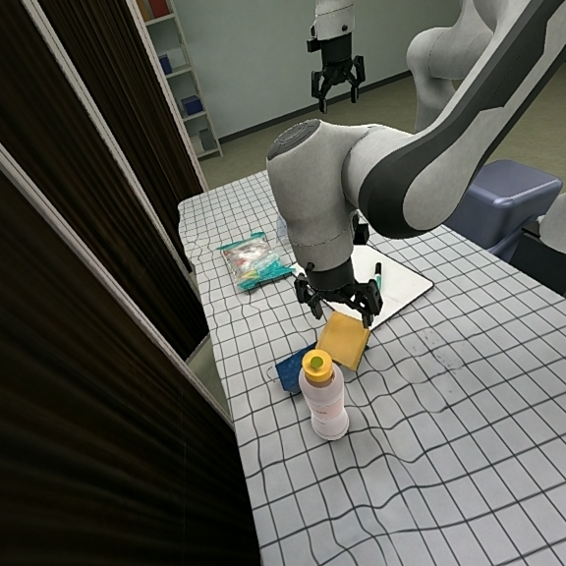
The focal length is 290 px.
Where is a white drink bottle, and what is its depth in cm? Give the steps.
Location: (323, 395)
Edge pixels: (308, 405), (343, 398)
Apparent size = √((343 - 308)² + (405 - 398)²) = 36 px
True size ≈ 5.1 cm
Depth = focal length · true size / apparent size = 290 · 5.1 / 36 = 41.1 cm
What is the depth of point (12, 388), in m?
0.277
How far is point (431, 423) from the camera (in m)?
0.484
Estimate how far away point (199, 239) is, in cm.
104.0
